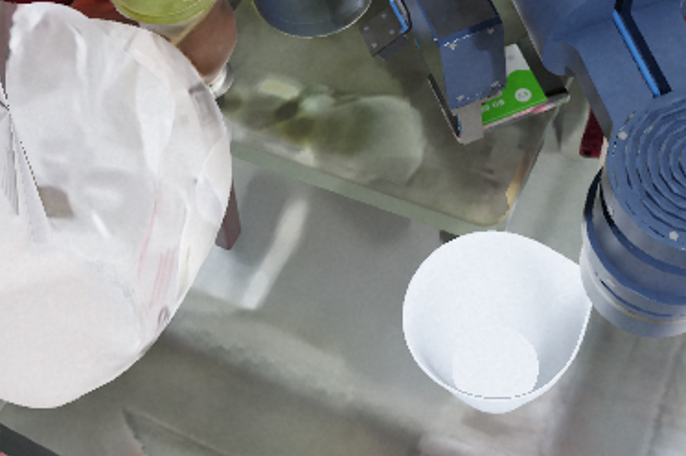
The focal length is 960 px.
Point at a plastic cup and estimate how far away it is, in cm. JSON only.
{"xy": [503, 339], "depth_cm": 69.5}
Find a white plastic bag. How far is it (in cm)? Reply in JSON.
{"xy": [48, 216], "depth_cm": 46.8}
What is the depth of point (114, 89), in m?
0.570
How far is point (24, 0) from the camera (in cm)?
127.4
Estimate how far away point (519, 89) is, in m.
0.792
